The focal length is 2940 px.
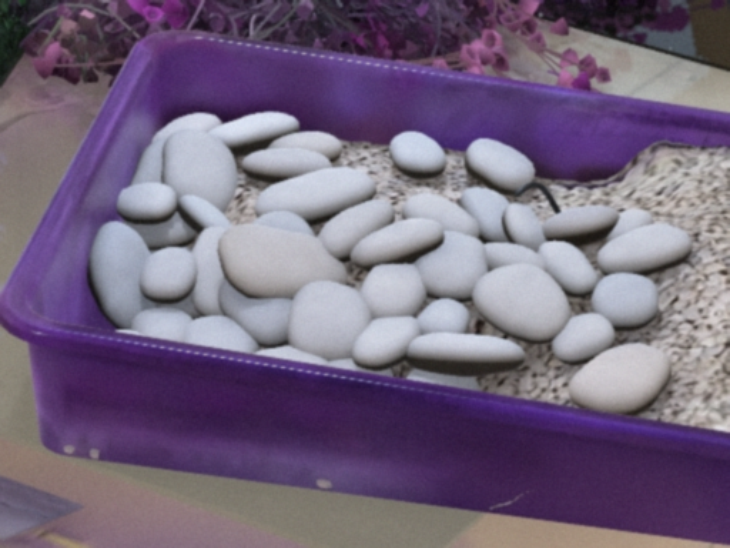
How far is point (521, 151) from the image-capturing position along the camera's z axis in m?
1.081

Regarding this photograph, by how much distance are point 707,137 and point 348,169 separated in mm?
136

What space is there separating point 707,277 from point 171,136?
0.670ft

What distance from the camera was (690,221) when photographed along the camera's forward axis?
1.008 m

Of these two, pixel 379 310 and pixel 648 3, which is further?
pixel 648 3

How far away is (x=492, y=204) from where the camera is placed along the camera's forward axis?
1017mm

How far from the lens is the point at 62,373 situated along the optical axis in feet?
2.968

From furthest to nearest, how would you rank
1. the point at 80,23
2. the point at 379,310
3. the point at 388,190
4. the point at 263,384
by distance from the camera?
1. the point at 80,23
2. the point at 388,190
3. the point at 379,310
4. the point at 263,384

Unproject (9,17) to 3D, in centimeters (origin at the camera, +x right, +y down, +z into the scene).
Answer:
(-14.5, -10.4, 119.8)

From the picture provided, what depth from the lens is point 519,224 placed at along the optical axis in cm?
100.3

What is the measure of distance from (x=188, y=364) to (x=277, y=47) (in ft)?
0.746

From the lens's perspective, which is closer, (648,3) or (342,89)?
(342,89)

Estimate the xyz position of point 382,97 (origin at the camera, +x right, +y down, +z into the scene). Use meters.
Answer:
(0.007, -0.065, 1.081)

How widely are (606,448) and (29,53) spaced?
0.383 m

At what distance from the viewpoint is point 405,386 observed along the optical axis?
879 millimetres

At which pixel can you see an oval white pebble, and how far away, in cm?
[657, 251], 98.0 cm

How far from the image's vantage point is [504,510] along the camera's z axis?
904 millimetres

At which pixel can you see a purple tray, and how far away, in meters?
(666, 488), 0.889 meters

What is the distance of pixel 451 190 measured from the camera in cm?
105.1
